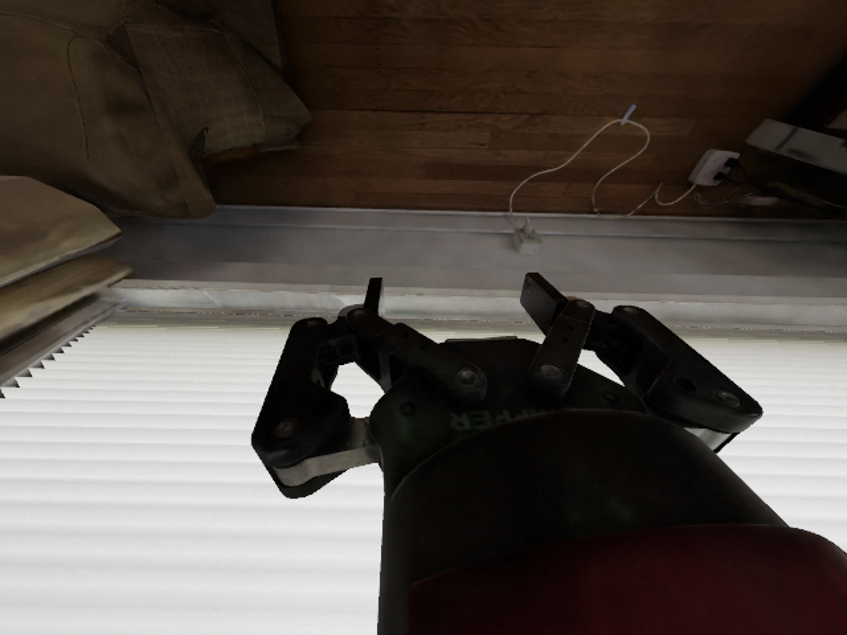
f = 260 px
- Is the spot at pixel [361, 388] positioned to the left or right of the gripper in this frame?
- Left
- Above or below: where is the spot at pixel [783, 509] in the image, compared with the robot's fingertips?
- Below
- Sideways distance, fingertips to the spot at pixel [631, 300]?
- Right: 345 millimetres
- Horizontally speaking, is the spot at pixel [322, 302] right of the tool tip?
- No
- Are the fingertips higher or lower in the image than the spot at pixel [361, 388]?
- Higher
